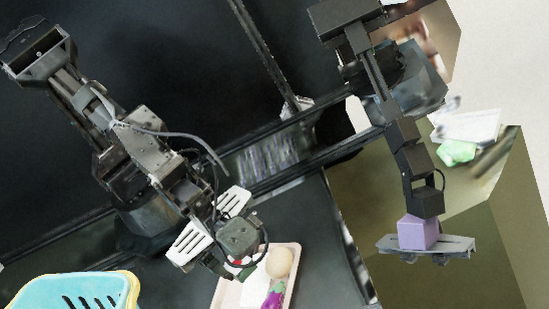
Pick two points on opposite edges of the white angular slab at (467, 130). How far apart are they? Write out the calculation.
Physical span ~ 15.0 cm
Edge pixels: (430, 137), (499, 126)
Span in the image = sqrt((499 - 430)**2 + (137 - 126)**2) = 70 px
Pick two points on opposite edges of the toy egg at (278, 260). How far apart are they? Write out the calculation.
Physical span ~ 5.7 cm
Edge pixels: (278, 246), (278, 279)
Span in the image = 279 - 246 = 33 px
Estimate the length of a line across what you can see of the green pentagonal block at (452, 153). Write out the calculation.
Physical span ~ 8.3 cm
Edge pixels: (436, 150), (473, 157)
Span in the image = sqrt((473 - 436)**2 + (157 - 150)**2) = 38 px
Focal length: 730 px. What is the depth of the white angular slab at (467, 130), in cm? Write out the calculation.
Depth = focal length * physical span / span in the image = 730 * 15.0 / 70 = 156.4 cm
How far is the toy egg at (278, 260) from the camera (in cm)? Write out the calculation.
Depth = focal length * physical span / span in the image = 730 * 5.7 / 33 = 126.1 cm
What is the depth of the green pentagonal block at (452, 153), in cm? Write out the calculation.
Depth = focal length * physical span / span in the image = 730 * 8.3 / 38 = 159.4 cm
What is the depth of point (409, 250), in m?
1.049
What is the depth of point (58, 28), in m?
1.089
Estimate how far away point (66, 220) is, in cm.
160.5
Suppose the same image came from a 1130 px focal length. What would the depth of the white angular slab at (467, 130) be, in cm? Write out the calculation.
Depth = focal length * physical span / span in the image = 1130 * 15.0 / 70 = 242.1 cm
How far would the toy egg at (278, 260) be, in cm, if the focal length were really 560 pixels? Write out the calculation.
Depth = focal length * physical span / span in the image = 560 * 5.7 / 33 = 96.7 cm
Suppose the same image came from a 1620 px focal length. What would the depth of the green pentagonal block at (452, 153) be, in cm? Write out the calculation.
Depth = focal length * physical span / span in the image = 1620 * 8.3 / 38 = 353.8 cm
